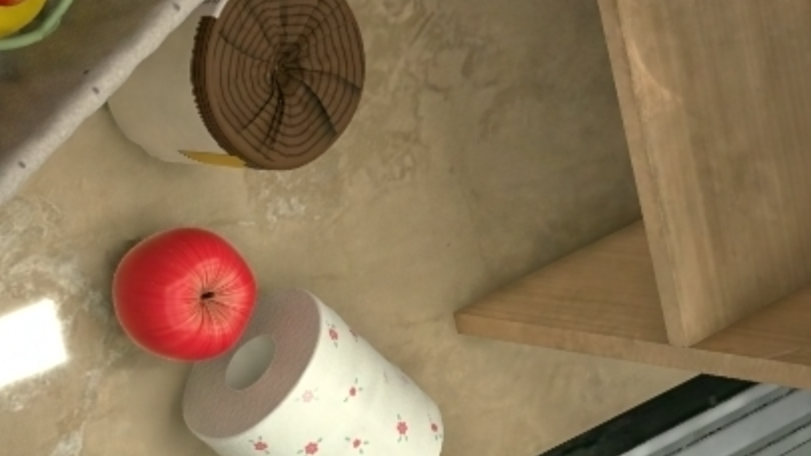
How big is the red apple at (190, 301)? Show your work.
True size ≈ 8.0 cm
Endpoints: (135, 246), (233, 343)
Size in pixels = √((233 − 135)² + (343 − 246)²) = 138 px
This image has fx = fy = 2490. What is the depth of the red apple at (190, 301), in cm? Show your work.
Depth = focal length × true size / size in pixels = 2490 × 8.0 / 138 = 144.3 cm
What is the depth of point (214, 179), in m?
1.497
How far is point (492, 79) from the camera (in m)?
1.622
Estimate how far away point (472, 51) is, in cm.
161.0
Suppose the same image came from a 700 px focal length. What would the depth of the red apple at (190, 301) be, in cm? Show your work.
Depth = focal length × true size / size in pixels = 700 × 8.0 / 138 = 40.6 cm
